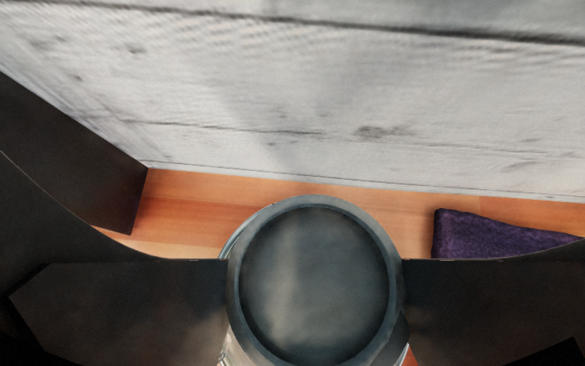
Prompt: The point at (48, 259) or the point at (308, 235), which one's closer?
Response: point at (48, 259)

Prompt: Measure how far the point at (241, 291) and the point at (48, 259) are from each other. Use cm. Number only.
Response: 7.8

Prompt: From where the camera stands, is the point at (384, 345) or the point at (60, 247) closer?
Response: point at (60, 247)

Prompt: Report the depth value at the point at (342, 233). Use cm. Number only.
Response: 10.5

Prompt: Distance from the point at (60, 247) to the point at (442, 235), in cm? Number only.
Response: 17.0

Prompt: Between the point at (442, 235) and the point at (241, 291), which is nearer the lens?
Response: point at (241, 291)

